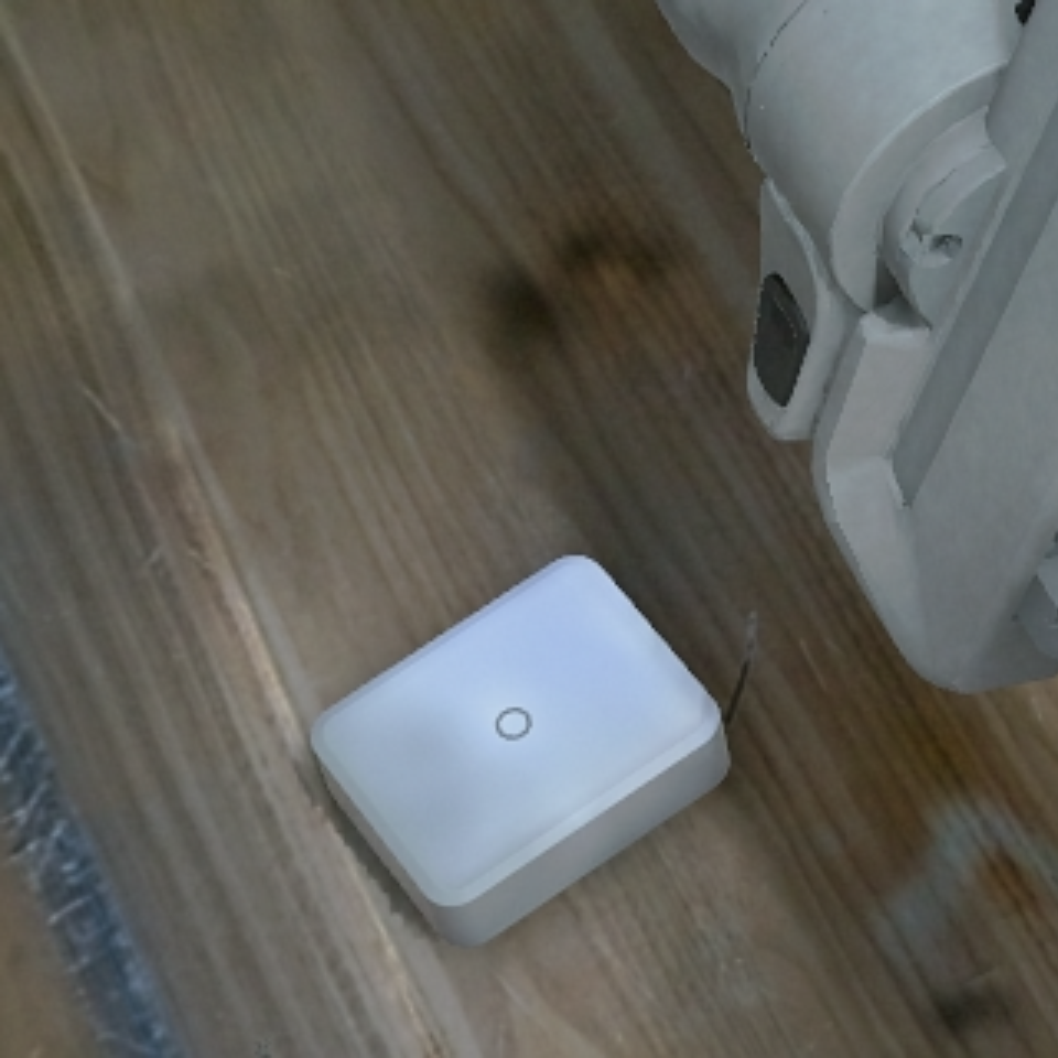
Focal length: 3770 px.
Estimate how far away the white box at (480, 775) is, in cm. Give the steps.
True size ≈ 10.1 cm
Edges: (373, 848), (669, 648)
Size in the image = √((669 - 373)² + (848 - 648)²) = 357 px
Distance = focal length × true size / size in the image = 3770 × 10.1 / 357 = 106.7 cm
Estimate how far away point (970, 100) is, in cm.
85.8
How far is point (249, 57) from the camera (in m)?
1.240
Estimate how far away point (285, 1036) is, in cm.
104.9
